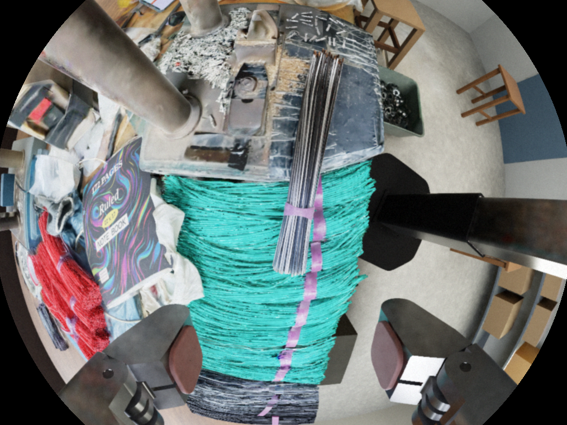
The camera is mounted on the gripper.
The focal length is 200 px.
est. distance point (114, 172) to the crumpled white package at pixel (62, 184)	12.0 centimetres
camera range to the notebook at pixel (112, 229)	21.4 centimetres
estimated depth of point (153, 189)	21.6 centimetres
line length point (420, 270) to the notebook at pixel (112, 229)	163.0 centimetres
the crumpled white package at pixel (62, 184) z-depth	18.9 centimetres
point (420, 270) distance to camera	118.2 centimetres
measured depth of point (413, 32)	60.0 centimetres
